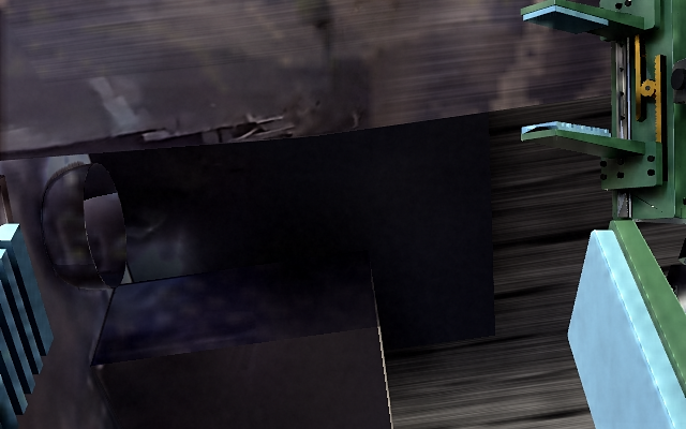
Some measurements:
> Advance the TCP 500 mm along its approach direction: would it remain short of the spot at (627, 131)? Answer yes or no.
No
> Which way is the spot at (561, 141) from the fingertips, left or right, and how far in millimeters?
Right 124 mm
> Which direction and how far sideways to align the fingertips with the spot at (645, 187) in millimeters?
Right 183 mm
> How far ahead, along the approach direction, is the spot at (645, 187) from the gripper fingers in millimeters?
294 mm
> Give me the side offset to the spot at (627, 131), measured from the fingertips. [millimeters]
Right 179 mm
